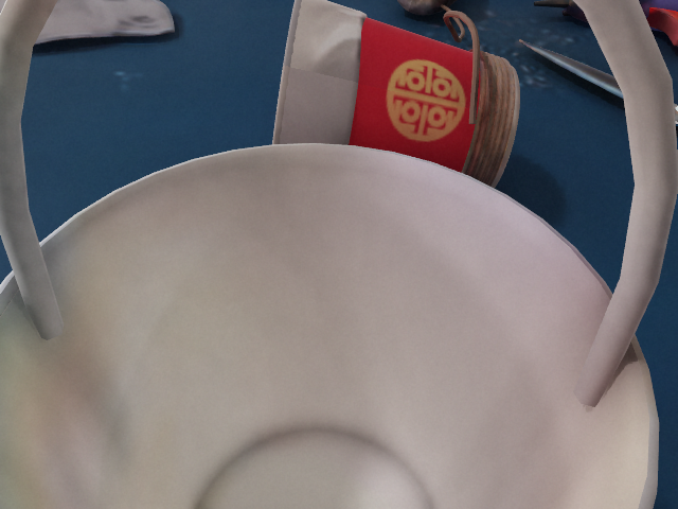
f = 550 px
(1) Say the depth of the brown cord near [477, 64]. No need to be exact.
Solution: 0.17 metres
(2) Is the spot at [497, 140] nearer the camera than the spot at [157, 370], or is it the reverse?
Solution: the spot at [157, 370]
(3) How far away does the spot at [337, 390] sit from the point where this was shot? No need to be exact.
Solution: 0.12 metres
